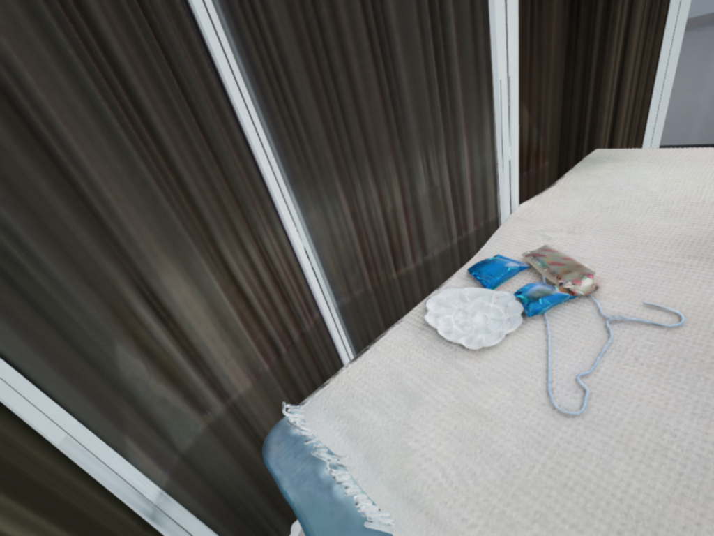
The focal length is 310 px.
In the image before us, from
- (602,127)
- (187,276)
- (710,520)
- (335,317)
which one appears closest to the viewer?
(710,520)

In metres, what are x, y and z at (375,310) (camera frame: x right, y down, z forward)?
(0.062, 0.144, 1.041)

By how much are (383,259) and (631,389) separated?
2.086 ft

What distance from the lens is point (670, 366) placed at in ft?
1.427

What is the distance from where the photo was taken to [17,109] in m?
0.414

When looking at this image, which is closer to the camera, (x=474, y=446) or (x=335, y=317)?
(x=474, y=446)

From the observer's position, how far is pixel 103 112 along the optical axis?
0.488 meters

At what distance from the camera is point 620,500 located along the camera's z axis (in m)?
0.331

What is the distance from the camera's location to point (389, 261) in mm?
962

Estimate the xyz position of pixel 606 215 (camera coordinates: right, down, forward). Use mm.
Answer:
(635, -134, 789)

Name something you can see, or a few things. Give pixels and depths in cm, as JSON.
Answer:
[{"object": "light blue bent wire", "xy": [587, 393], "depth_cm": 42.8}, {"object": "white flower shaped tray", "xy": [502, 315], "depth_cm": 58.4}, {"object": "blue packet", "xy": [542, 300], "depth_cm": 56.7}, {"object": "gold snack packet", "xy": [576, 280], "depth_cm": 57.5}]

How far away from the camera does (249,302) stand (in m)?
0.748

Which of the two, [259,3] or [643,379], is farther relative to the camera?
[259,3]

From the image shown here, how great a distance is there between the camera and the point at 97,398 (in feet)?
1.643

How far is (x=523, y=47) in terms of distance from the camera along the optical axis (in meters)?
1.184

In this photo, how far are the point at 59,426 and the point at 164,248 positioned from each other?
0.303m

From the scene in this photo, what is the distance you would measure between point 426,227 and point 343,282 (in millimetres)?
302

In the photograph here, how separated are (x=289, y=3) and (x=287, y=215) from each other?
1.447ft
